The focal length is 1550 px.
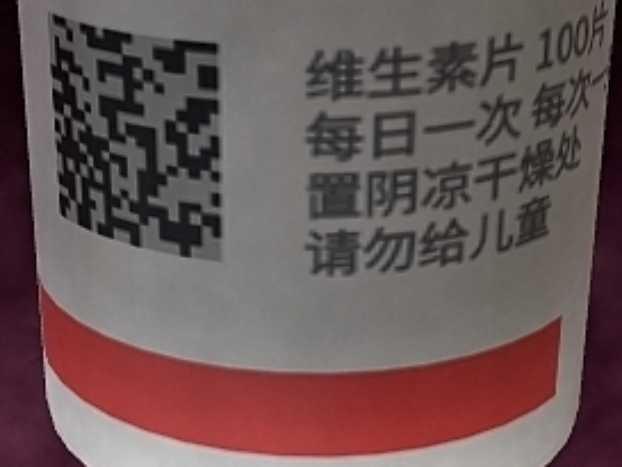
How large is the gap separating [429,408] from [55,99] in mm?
28

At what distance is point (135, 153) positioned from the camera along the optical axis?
0.085 meters

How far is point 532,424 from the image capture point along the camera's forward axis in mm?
95

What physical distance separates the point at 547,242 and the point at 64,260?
0.028 m

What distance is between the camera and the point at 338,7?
7.9 centimetres

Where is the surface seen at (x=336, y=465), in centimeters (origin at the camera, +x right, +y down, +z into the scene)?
(0.1, 1.3, 8.9)

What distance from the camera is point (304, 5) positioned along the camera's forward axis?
7.9cm

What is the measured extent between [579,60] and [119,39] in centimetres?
2.6

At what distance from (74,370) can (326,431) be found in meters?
0.017

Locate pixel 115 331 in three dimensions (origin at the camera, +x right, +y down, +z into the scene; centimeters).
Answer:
(-1.1, 0.6, 9.0)

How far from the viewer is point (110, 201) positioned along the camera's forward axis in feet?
0.287

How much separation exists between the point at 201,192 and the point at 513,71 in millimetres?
18

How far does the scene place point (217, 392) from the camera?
88 mm

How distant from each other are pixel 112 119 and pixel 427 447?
26 mm

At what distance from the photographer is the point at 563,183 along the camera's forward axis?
0.296ft

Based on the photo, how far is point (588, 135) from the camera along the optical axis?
9.2cm

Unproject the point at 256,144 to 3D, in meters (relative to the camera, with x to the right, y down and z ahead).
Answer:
(-0.003, -0.005, 0.082)

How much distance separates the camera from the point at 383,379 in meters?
0.088
